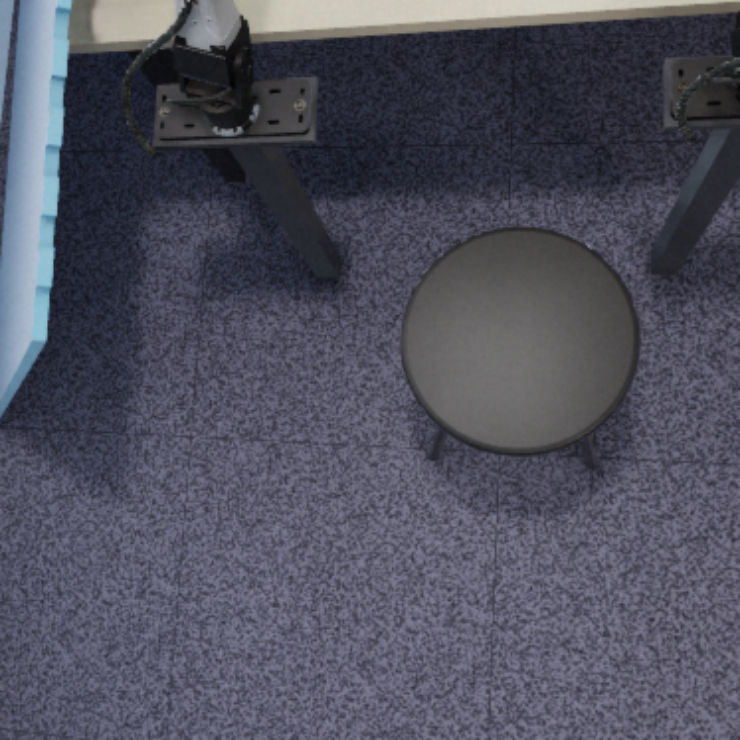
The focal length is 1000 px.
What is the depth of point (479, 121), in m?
1.961
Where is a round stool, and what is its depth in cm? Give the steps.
Pixel: (521, 297)
Opposite edges: (399, 339), (640, 351)
Apparent size = sqrt((640 - 399)**2 + (351 - 339)**2) = 241 px
Real size ~ 33.7 cm
Depth = focal length * real size / apparent size = 1000 * 33.7 / 241 = 139.8 cm
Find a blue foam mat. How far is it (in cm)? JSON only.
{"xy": [50, 119], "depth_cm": 114.8}
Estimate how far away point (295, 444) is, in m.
1.943
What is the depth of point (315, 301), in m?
1.978
